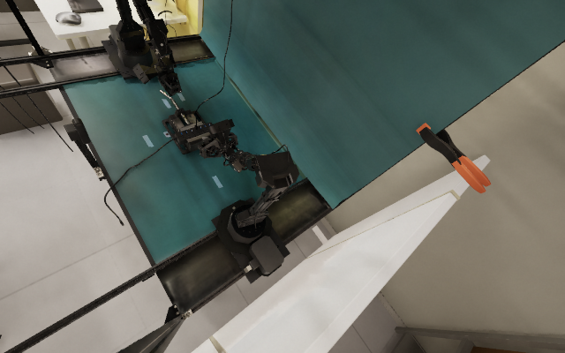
> Find the distance between the surface at (139, 3) and the mouse @ (63, 15).
roughly 65.9 centimetres
> How far is the mouse @ (63, 15) beyond the surface at (176, 186) as seen from the camera?
roughly 20.7 centimetres
> How far back from the lens is the bench vise @ (177, 121)?
roughly 103.9 centimetres
> Check: the surface at (484, 335) nearer than 50 centimetres to camera? Answer yes or no.
no
> Along the viewing direction, how far away is the surface at (464, 270)?
roughly 116.3 centimetres
> How far away does the surface at (485, 311) sit from the point where this was shot?
roughly 116.7 centimetres
